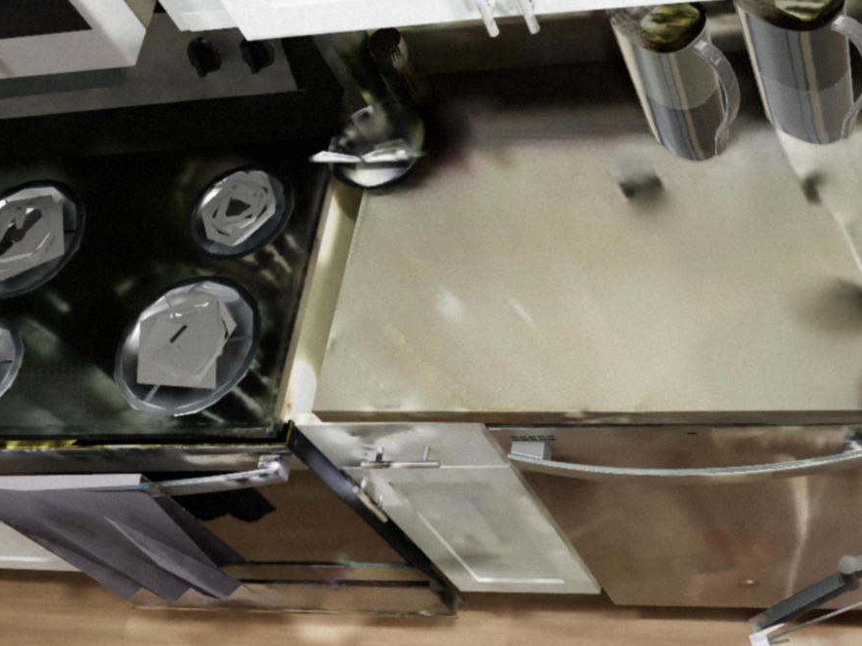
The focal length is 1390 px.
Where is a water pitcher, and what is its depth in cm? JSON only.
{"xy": [692, 122], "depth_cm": 202.7}
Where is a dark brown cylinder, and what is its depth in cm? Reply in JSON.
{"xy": [408, 77], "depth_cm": 222.6}
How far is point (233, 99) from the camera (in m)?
2.31
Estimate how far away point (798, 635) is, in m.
2.72
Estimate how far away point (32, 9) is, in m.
1.71
